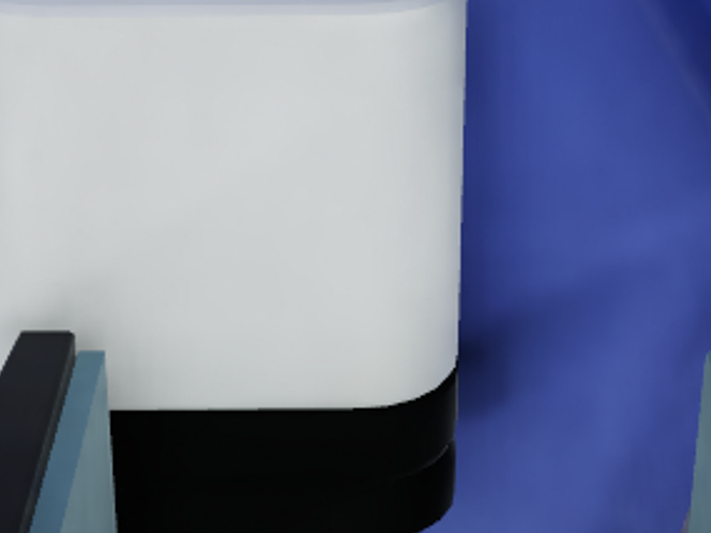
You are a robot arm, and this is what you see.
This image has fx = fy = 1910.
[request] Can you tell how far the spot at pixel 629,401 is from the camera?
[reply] 6.9 inches
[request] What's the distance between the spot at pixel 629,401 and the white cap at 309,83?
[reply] 2.0 inches
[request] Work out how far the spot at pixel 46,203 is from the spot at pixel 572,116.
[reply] 1.8 inches
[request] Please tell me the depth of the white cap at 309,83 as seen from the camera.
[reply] 5.6 inches
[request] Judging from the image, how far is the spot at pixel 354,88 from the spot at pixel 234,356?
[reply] 0.9 inches
